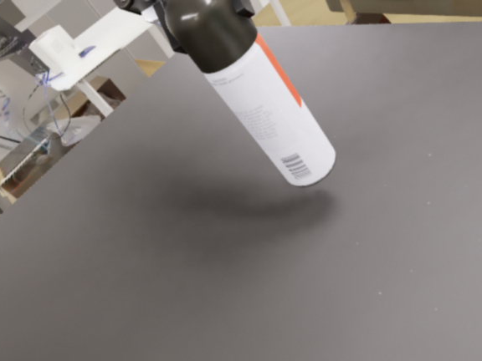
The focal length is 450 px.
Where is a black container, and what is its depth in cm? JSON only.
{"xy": [200, 37], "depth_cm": 30.5}
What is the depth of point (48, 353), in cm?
50.9
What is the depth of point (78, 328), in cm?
51.2
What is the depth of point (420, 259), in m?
0.363
